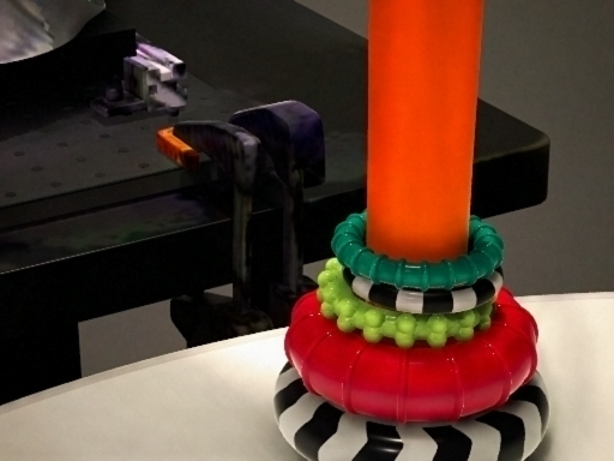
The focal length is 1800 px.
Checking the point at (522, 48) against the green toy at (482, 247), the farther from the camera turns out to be the point at (522, 48).
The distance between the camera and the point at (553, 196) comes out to 209.5 centimeters.
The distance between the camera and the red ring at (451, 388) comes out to 64.2 centimeters.
